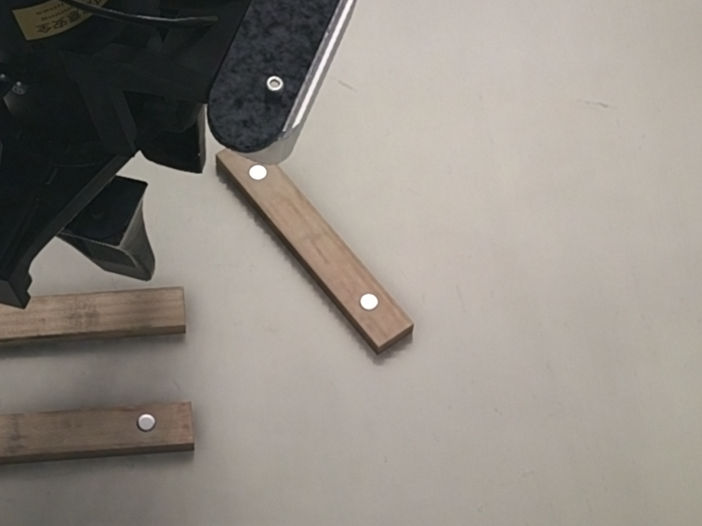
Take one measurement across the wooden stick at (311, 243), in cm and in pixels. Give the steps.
Actual size: about 1.9 cm
Opposite edges: (295, 258), (331, 228)
Apparent size = sqrt((331 - 295)^2 + (258 - 228)^2) = 47 px
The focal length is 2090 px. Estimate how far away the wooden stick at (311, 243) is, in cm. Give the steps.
Depth = focal length * actual size / apparent size = 2090 * 1.9 / 47 = 84.5 cm
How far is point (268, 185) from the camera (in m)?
0.84
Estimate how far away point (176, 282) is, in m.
0.83
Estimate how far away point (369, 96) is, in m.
0.88
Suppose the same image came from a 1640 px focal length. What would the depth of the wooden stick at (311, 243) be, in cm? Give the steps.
Depth = focal length * actual size / apparent size = 1640 * 1.9 / 47 = 66.3 cm
